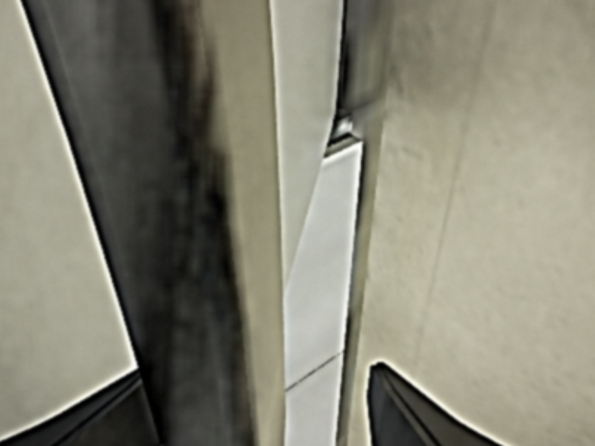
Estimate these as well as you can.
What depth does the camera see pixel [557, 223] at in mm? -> The camera is 729 mm from pixel [557, 223].
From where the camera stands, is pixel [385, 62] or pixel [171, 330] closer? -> The closer one is pixel [171, 330].
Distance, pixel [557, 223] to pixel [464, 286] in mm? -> Somewhere around 216 mm.
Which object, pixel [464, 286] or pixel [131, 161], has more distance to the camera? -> Pixel [464, 286], by depth.
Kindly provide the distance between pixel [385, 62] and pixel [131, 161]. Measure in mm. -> My estimate is 808 mm.
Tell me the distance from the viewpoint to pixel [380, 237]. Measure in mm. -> Roughly 1031 mm from the viewpoint.
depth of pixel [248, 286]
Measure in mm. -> Somewhere near 83 mm.
